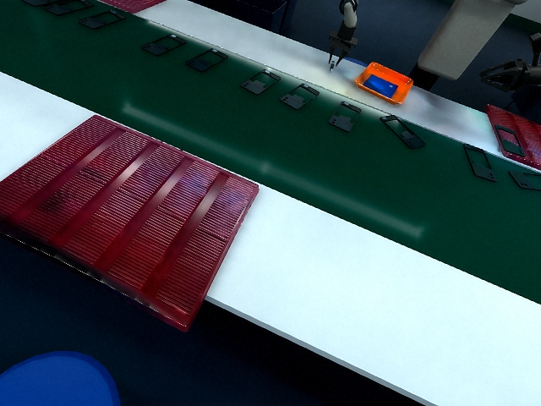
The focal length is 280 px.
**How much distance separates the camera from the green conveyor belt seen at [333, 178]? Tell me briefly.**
76.1 centimeters or so.

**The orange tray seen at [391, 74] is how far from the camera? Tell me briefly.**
122.0 centimeters, roughly.

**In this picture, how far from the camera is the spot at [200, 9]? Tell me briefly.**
I'd estimate 122.4 centimeters.

